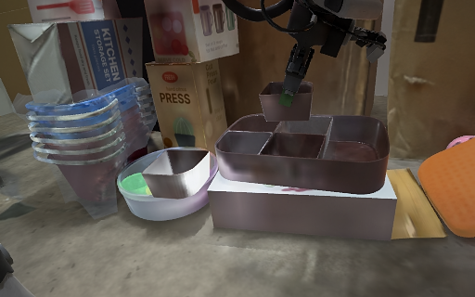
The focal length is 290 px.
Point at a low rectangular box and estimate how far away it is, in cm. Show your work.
Location: (227, 206)
Edge pixels: (210, 207), (429, 203)
Apparent size = √((429 - 210)² + (207 - 203)²) = 219 px
Real size ≈ 40.9 cm
Distance = focal length · real size / apparent size = 290 · 40.9 / 219 = 54.2 cm
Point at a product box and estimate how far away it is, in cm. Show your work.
Location: (58, 49)
Edge pixels: (75, 21), (78, 90)
Apparent size = √((78 - 75)² + (90 - 21)²) = 69 px
Real size ≈ 12.6 cm
Distance = focal length · real size / apparent size = 290 · 12.6 / 69 = 53.0 cm
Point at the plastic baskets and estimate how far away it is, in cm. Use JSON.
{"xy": [64, 128], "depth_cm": 54.5}
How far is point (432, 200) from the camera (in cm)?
52.0
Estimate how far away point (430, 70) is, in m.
0.59
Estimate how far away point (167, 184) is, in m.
0.51
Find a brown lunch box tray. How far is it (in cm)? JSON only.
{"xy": [365, 151], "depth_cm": 57.9}
